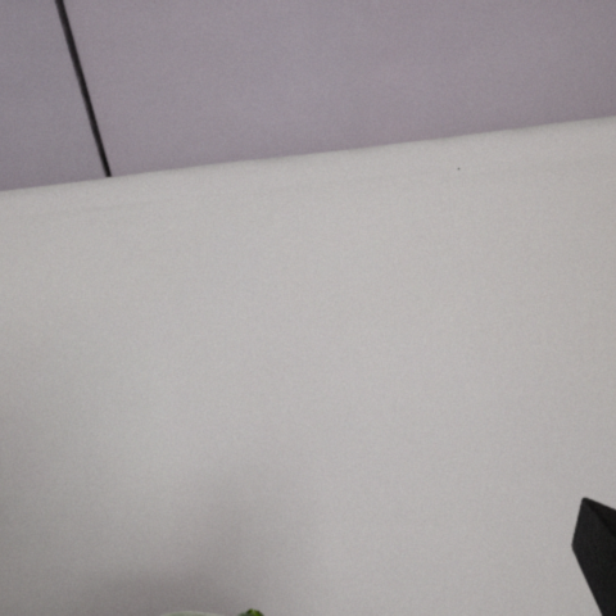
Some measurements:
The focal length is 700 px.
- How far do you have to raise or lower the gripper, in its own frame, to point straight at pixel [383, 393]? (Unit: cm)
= down 7.4
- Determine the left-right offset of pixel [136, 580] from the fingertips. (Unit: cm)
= left 5.0
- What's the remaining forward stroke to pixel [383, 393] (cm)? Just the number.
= 16.6
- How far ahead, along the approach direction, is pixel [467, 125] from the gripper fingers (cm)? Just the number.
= 28.3
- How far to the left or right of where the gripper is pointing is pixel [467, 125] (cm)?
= right 10.3
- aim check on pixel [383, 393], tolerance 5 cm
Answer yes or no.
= No
